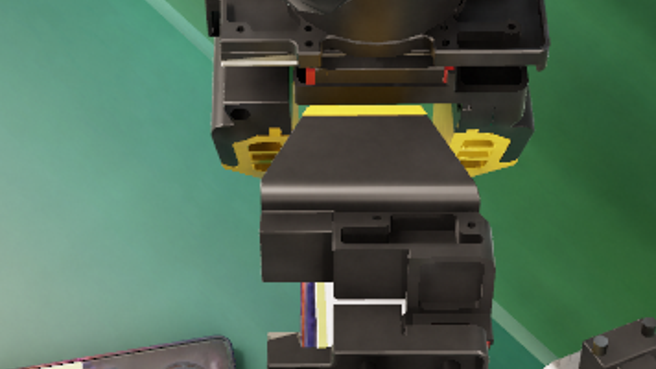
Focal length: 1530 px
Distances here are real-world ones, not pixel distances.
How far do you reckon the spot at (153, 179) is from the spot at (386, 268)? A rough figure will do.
25 centimeters

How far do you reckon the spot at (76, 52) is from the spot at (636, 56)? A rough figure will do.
24 centimeters

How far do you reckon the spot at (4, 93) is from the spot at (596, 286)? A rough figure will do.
26 centimeters

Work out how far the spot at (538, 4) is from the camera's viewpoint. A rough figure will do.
46 centimeters

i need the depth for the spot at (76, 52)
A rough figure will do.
67 centimeters

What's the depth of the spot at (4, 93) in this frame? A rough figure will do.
66 centimeters

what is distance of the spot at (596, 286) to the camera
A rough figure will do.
63 centimeters

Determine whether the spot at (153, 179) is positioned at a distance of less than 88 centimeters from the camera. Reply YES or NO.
YES

